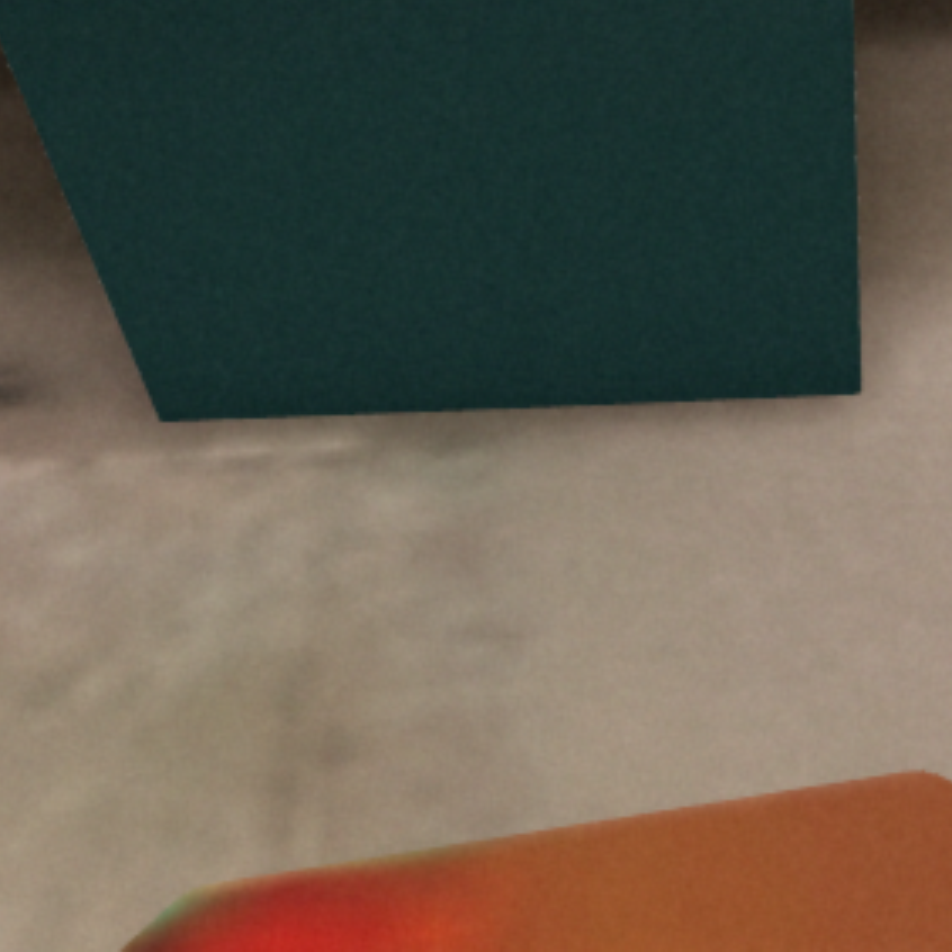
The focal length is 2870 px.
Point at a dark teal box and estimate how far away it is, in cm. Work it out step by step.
Pixel: (369, 190)
Edges: (13, 78), (853, 43)
Size in the image = √((853 − 13)² + (78 − 43)²) = 841 px
Real size ≈ 21.0 cm
Distance = focal length × real size ÷ size in the image = 2870 × 21.0 ÷ 841 = 71.7 cm
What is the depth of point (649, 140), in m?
0.725
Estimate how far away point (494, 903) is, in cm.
46.1
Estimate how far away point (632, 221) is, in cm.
73.0
